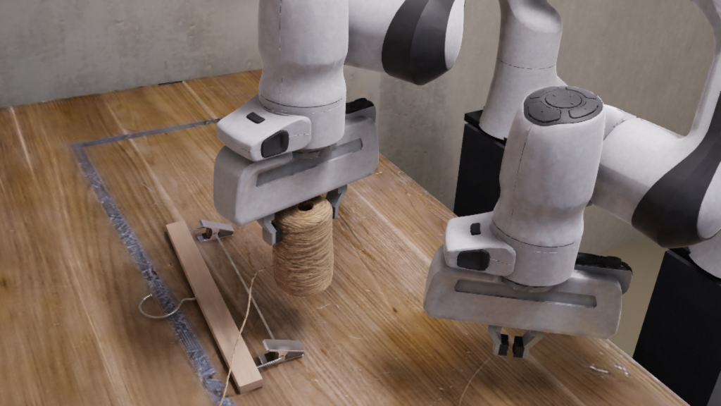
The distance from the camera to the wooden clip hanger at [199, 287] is 964 mm.
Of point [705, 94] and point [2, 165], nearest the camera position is point [705, 94].
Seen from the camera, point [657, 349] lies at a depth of 1174 mm.
